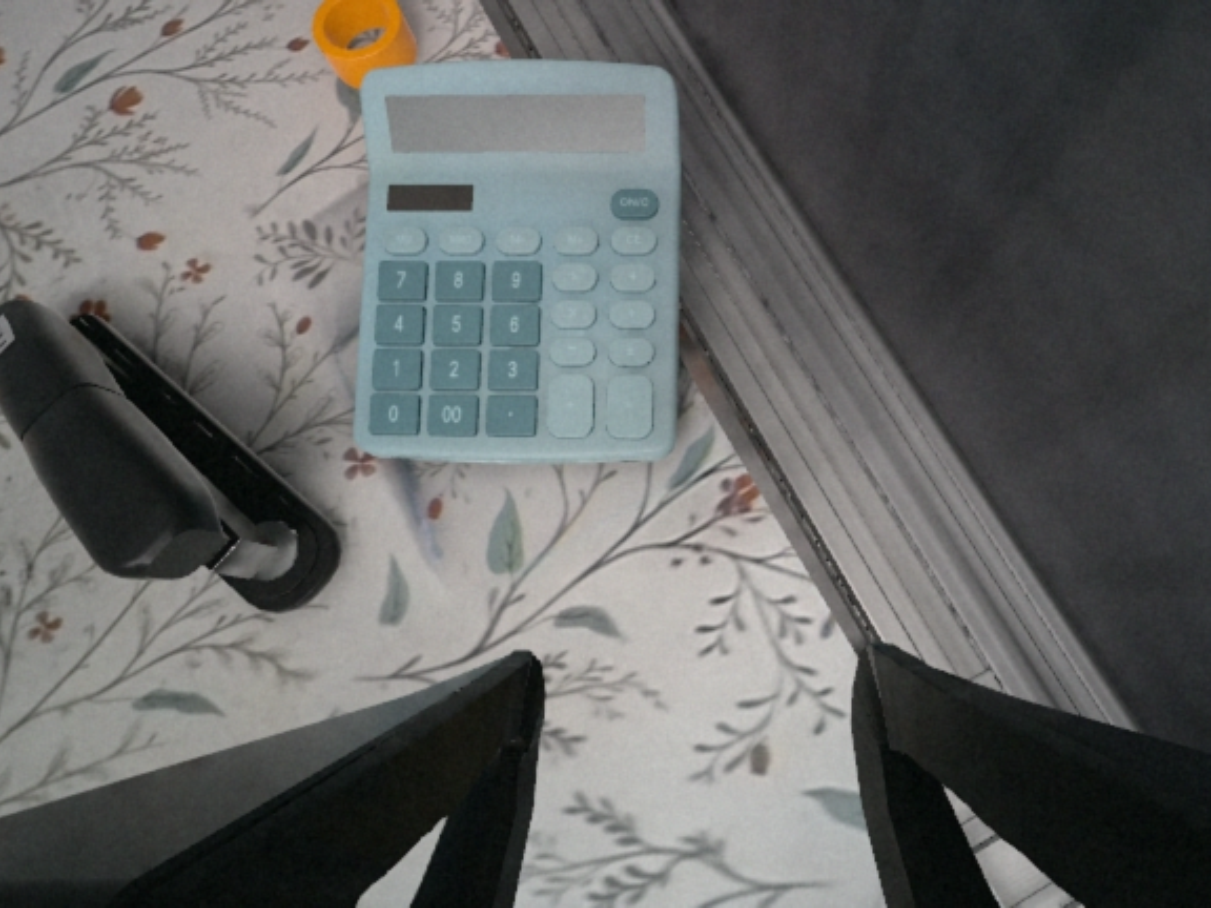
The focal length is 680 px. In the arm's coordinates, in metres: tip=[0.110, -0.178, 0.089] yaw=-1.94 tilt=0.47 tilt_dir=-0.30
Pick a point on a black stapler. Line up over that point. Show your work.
Black stapler: at (146, 509)
Where the gripper would land: (702, 649)
Error right in the image: about -0.154 m
Error up in the image: about 0.040 m
Image right, in the arm's axes = (cos(yaw), sin(yaw)) = (cos(-1.94), sin(-1.94)) = (-0.361, -0.933)
Image up, in the arm's axes = (-sin(yaw), cos(yaw)) = (0.933, -0.361)
Move = error right * image right + error up * image up = -0.154 * (-0.361, -0.933) + 0.040 * (0.933, -0.361) = (0.093, 0.129) m
Goal = tip + move = (0.110, -0.178) + (0.093, 0.129) = (0.203, -0.049) m
Length of the move = sqrt(0.093^2 + 0.129^2) = 0.159 m
Lined up already (within 0.02 m)? 0.159 >= 0.02, so no
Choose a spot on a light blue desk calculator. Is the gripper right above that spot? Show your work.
Light blue desk calculator: at (545, 255)
Where the gripper would land: (702, 649)
Error right in the image: about -0.058 m
Error up in the image: about 0.144 m
Image right, in the arm's axes = (cos(yaw), sin(yaw)) = (cos(-1.94), sin(-1.94)) = (-0.361, -0.933)
Image up, in the arm's axes = (-sin(yaw), cos(yaw)) = (0.933, -0.361)
Move = error right * image right + error up * image up = -0.058 * (-0.361, -0.933) + 0.144 * (0.933, -0.361) = (0.155, 0.002) m
Goal = tip + move = (0.110, -0.178) + (0.155, 0.002) = (0.265, -0.176) m
Length of the move = sqrt(0.155^2 + 0.002^2) = 0.155 m
Lined up (within 0.02 m)? 0.155 >= 0.02, so no
